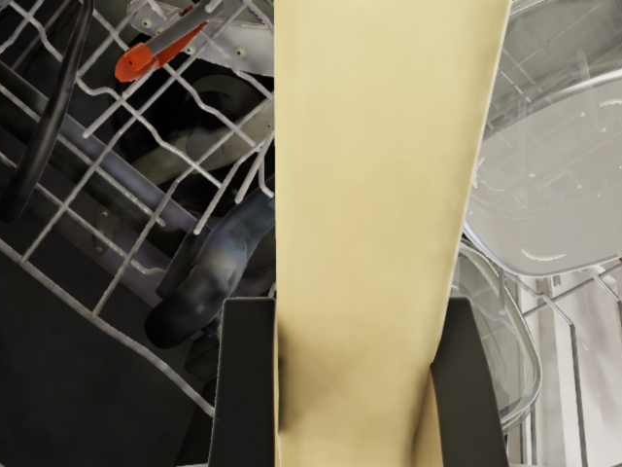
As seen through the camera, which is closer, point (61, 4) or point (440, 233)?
point (440, 233)

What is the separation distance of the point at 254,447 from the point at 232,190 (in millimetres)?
1011

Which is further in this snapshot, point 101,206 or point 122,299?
point 122,299

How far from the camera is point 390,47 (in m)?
0.076

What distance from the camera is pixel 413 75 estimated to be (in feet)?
0.252

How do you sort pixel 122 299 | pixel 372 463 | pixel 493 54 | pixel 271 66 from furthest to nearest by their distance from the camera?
pixel 122 299
pixel 271 66
pixel 372 463
pixel 493 54

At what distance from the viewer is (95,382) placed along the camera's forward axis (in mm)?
1122

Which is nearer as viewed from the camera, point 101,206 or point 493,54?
point 493,54

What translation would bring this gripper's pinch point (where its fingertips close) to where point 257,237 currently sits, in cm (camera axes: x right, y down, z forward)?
(-4.6, -1.3, 49.4)

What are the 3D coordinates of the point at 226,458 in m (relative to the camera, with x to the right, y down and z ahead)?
(-0.009, 0.024, 0.086)

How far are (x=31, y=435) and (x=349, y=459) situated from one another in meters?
0.996

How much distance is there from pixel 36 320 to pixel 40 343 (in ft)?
0.116

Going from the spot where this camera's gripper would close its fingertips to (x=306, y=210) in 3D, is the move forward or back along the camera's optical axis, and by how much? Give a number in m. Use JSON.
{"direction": "back", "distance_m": 0.024}

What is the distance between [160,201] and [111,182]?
0.044 metres

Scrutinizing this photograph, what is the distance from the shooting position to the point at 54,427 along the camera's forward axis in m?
1.041

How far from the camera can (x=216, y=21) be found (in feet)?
1.872

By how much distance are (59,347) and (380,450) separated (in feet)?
3.514

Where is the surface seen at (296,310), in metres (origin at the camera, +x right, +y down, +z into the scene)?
(-0.002, 0.010, 0.100)

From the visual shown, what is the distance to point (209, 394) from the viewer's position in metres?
1.225

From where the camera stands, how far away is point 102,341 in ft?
3.828

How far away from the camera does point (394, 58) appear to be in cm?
7.6

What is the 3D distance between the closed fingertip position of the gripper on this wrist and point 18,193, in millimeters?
442

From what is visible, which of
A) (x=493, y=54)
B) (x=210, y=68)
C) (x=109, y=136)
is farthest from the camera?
(x=109, y=136)

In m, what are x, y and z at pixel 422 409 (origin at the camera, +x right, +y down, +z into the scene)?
(0.014, 0.022, 0.102)

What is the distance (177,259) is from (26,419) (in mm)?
554

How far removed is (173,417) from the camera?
1188 mm

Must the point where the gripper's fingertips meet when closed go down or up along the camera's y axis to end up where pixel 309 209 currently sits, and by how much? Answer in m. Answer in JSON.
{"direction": "up", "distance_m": 0.019}
